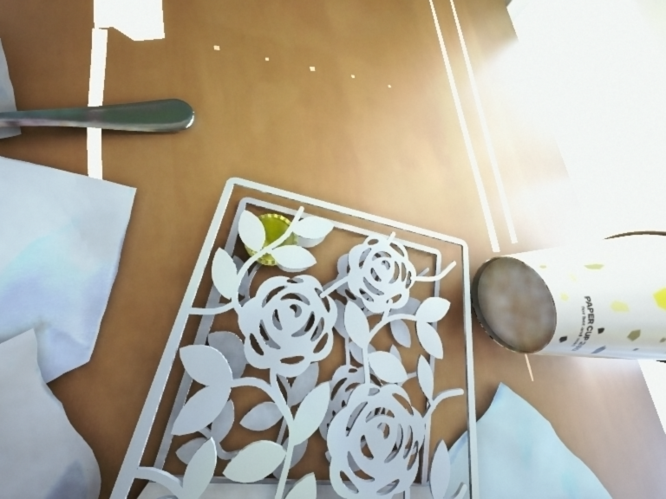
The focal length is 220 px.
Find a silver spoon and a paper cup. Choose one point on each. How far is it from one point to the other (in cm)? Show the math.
Silver spoon: at (177, 118), depth: about 14.2 cm
Paper cup: at (559, 286), depth: about 11.5 cm
Difference in the image plane: about 24.1 cm
Depth difference = 14.2 - 11.5 = 2.7 cm
Distance = sqrt(difference in the image plane^2 + depth difference^2) = sqrt(24.1^2 + 2.7^2) = 24.3 cm
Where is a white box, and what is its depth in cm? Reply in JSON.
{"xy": [227, 376], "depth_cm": 9.4}
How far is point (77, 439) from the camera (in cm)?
9.3
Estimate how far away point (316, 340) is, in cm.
10.7
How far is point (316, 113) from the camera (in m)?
0.171
